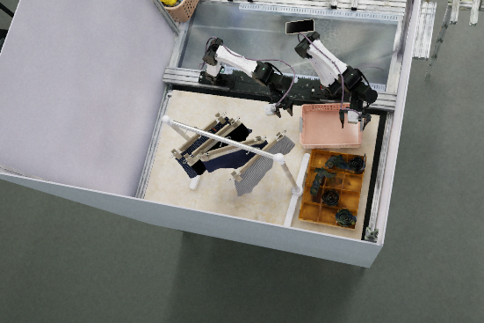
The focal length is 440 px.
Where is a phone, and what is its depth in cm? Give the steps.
Position in the image: (299, 25)
Edges: (285, 28), (314, 25)
Apparent size = √((314 - 285)² + (28 - 25)²) = 29 px
Physical size ≈ 15.6 cm
Distance = focal length · physical size / apparent size = 440 · 15.6 / 29 = 236.7 cm
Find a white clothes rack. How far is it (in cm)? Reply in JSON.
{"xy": [299, 188], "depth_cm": 207.2}
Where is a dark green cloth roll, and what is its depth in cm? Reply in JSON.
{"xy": [350, 218], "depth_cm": 196.7}
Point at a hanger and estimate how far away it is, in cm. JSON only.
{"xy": [241, 170], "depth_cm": 169.8}
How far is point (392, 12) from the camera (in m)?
2.271
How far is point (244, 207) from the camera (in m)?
2.142
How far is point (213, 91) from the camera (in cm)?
239.3
